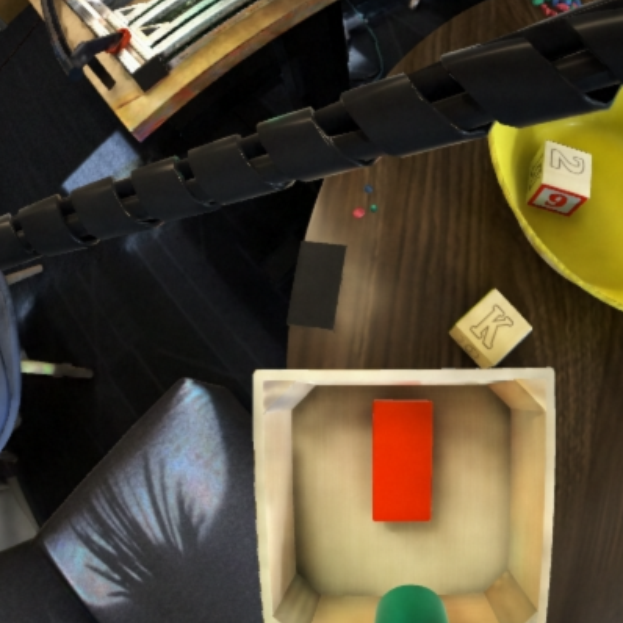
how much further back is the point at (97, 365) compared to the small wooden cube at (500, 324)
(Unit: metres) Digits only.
1.22
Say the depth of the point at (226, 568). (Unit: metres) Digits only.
0.84
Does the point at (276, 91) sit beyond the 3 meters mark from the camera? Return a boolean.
false
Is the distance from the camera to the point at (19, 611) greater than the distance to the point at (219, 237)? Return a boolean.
false
